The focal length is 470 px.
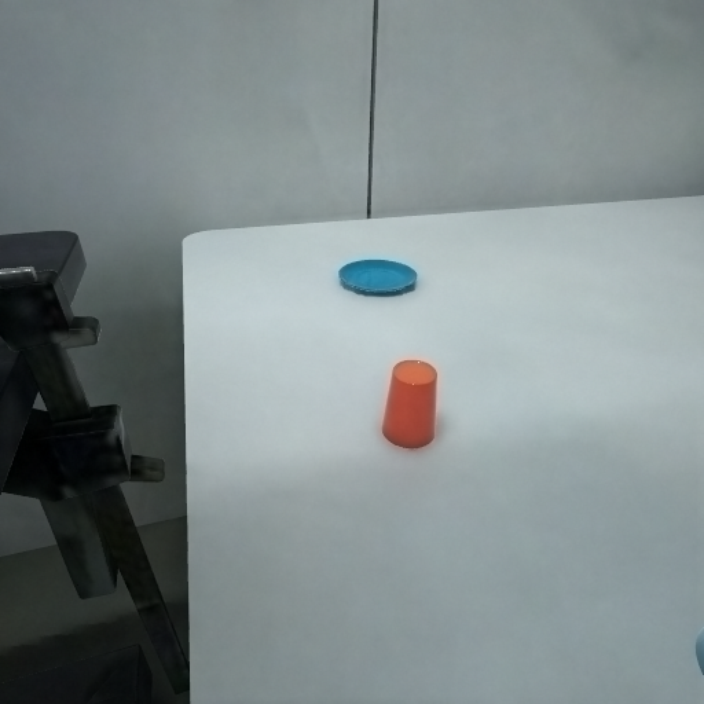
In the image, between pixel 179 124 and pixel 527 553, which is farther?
pixel 179 124

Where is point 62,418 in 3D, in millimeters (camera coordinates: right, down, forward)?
(-154, 36, 249)

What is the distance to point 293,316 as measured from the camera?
1.658 feet

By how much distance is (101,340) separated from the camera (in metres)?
0.80

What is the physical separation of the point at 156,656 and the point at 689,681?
872mm

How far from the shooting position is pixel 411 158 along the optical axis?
2.609 ft

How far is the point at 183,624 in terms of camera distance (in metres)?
0.86

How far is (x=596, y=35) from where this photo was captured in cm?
77.9

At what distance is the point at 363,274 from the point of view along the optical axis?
0.60m

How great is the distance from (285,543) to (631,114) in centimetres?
99.7

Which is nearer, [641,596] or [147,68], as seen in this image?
[641,596]

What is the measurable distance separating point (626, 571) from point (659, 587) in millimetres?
16

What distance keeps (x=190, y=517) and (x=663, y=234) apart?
0.85m

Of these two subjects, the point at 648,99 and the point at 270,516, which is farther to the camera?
the point at 648,99

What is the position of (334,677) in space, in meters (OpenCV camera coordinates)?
(-0.008, 0.147, 0.211)

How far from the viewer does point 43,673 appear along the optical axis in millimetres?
620

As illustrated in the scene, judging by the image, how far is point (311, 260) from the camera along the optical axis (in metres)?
0.65
